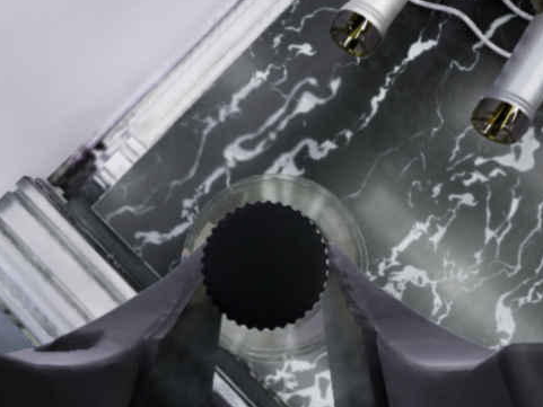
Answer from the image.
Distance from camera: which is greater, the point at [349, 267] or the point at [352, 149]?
point at [352, 149]
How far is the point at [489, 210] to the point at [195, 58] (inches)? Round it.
12
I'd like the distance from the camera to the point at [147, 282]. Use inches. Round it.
17
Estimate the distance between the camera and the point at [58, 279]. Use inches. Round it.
16
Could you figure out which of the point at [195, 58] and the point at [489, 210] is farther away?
point at [195, 58]
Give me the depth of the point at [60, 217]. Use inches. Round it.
16
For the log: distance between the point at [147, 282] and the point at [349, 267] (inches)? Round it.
13
